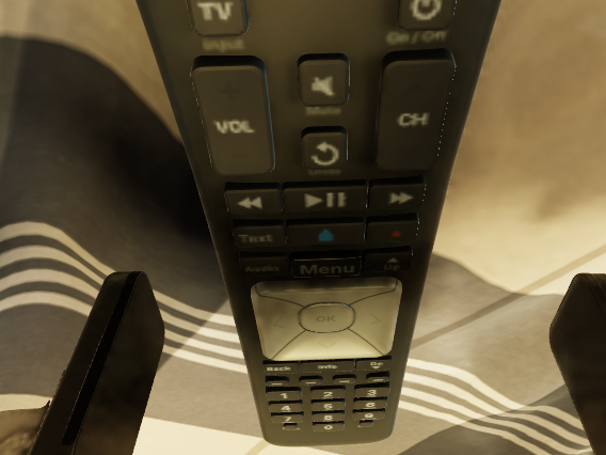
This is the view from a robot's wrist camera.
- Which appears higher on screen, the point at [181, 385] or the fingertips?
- The fingertips.
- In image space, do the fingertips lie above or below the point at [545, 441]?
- Above.
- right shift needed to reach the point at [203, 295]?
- No.
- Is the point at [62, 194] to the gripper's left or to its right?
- Left.
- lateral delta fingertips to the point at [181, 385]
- 6.5 cm left.
